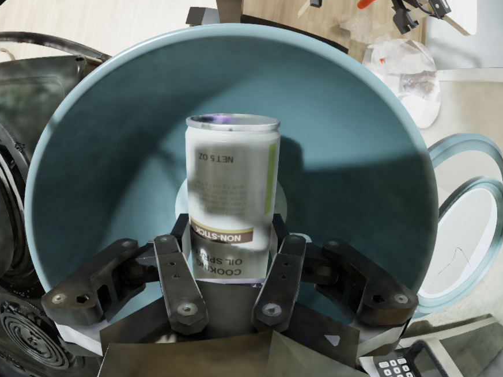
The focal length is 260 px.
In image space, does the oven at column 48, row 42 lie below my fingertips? no
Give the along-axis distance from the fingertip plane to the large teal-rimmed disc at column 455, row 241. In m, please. 0.066m
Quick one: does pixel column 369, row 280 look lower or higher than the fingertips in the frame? lower
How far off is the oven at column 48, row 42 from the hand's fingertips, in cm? 30.3cm
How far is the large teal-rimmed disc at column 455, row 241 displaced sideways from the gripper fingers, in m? 0.310m to the right
